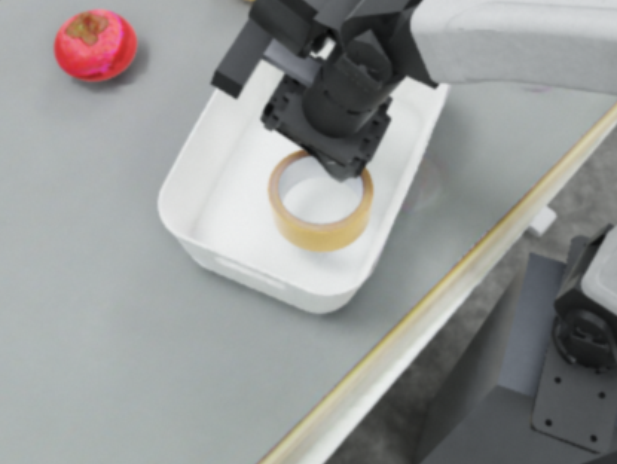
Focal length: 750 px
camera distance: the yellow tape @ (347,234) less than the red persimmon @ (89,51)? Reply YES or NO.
YES
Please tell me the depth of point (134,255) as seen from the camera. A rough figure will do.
76 centimeters
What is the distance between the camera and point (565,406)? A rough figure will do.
69 centimeters
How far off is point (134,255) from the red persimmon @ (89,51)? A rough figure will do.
22 centimeters
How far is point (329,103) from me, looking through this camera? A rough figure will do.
58 centimeters
